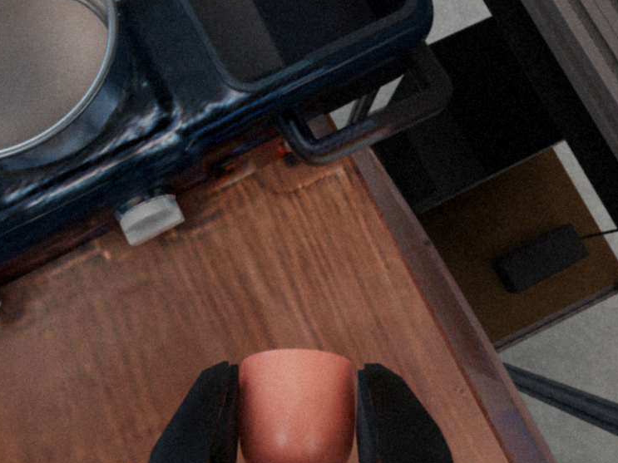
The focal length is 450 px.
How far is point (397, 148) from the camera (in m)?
0.674
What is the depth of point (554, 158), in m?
0.789
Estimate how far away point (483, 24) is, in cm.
50.2
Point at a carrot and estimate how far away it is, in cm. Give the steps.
Position in the image: (304, 442)
Edge pixels: (238, 413), (355, 413)
Span in the image = 355 - 238 = 117 px
Physical span: about 3.5 cm
Distance from the camera = focal length * physical span / span in the image = 450 * 3.5 / 117 = 13.5 cm
